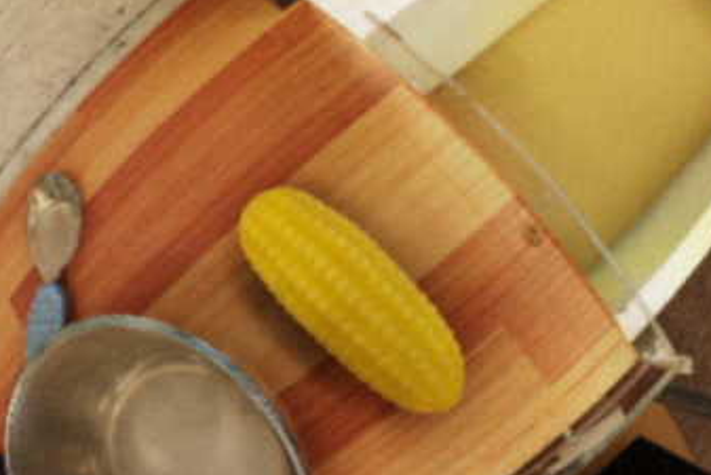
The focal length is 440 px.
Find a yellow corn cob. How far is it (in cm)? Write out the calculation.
Pixel: (298, 252)
Edge pixels: (253, 198), (457, 402)
Apparent span = √((457 − 253)² + (402 − 198)²) = 288 px
Real span ≈ 8.7 cm
Distance from the camera = focal length × real span / apparent span = 440 × 8.7 / 288 = 13.3 cm
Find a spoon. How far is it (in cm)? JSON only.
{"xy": [47, 212], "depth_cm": 18.1}
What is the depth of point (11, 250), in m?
0.190
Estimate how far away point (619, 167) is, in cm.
21.7
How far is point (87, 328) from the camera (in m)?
0.125
